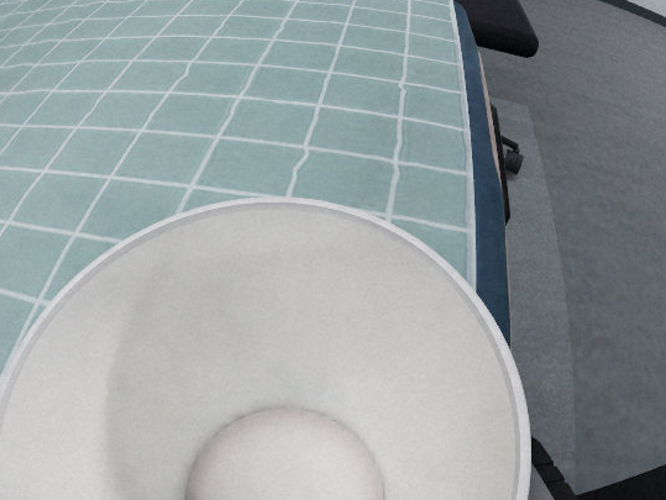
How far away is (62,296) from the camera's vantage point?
2.32 inches

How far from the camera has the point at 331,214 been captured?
2.77 inches

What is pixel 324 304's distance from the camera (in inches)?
3.43

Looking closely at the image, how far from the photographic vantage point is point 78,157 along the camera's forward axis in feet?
0.746

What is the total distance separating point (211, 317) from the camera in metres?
0.088

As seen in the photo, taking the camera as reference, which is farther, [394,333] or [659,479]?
[659,479]

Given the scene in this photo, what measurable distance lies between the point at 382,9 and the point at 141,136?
0.235 metres

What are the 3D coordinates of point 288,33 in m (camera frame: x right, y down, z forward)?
(-0.031, -0.161, 0.315)

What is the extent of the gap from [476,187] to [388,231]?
0.177 metres

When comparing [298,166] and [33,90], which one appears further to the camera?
[33,90]

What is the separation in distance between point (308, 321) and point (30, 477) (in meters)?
0.060

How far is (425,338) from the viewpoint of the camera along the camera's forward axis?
7.4 cm

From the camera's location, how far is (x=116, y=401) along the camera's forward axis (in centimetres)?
7.7

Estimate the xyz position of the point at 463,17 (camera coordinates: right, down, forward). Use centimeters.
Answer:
(11.8, -20.7, 36.3)

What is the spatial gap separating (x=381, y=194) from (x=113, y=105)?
177 millimetres

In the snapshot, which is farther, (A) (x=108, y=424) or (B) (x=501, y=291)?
(B) (x=501, y=291)

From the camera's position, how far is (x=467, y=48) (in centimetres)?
32.5

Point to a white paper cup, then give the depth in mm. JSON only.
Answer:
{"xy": [172, 489], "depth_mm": 101}
